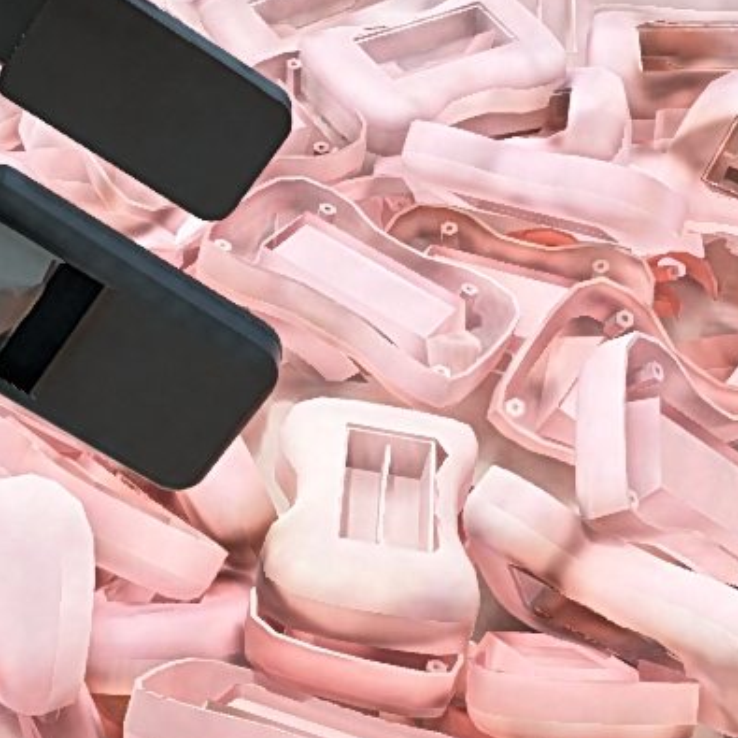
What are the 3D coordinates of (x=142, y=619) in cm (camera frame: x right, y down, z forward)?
(-5.5, 6.0, 44.8)

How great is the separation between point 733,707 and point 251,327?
25.8cm

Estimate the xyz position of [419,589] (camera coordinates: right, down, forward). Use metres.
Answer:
(0.012, 0.050, 0.424)

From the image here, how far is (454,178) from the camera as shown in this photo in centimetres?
57.1

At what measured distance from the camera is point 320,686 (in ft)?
1.405

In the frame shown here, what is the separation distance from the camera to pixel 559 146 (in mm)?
603

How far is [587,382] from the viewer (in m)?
0.451

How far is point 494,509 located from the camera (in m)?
0.448

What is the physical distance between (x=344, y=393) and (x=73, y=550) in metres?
0.145

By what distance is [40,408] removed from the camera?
0.675ft

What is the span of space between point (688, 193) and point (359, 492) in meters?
0.173

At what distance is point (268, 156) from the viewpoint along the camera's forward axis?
272 mm

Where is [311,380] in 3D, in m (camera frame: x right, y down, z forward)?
(-0.017, 0.003, 0.552)

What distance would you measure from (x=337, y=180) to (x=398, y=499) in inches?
5.83

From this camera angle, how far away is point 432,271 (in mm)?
536

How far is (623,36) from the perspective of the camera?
0.661 meters

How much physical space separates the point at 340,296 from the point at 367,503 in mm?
68

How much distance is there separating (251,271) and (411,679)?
13.6 cm
